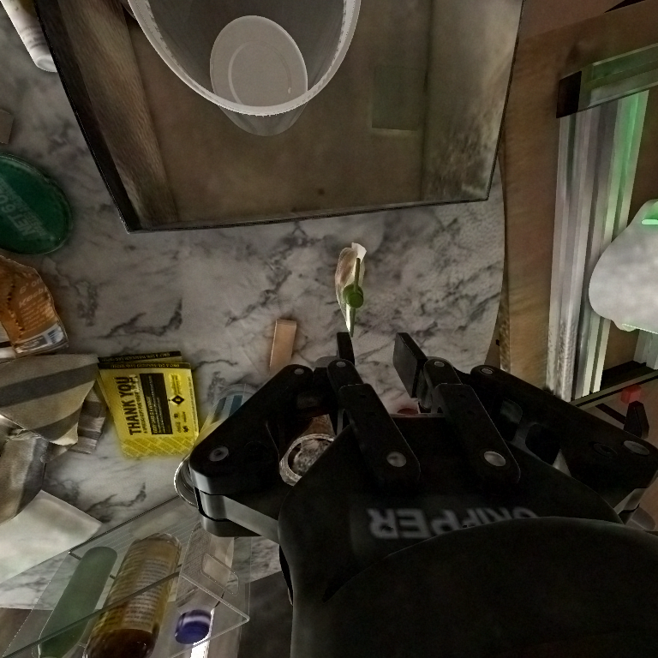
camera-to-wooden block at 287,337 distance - 34.9 cm
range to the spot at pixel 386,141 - 29.5 cm
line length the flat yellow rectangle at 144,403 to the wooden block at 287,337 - 20.8 cm
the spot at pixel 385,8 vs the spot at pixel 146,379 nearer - The spot at pixel 385,8
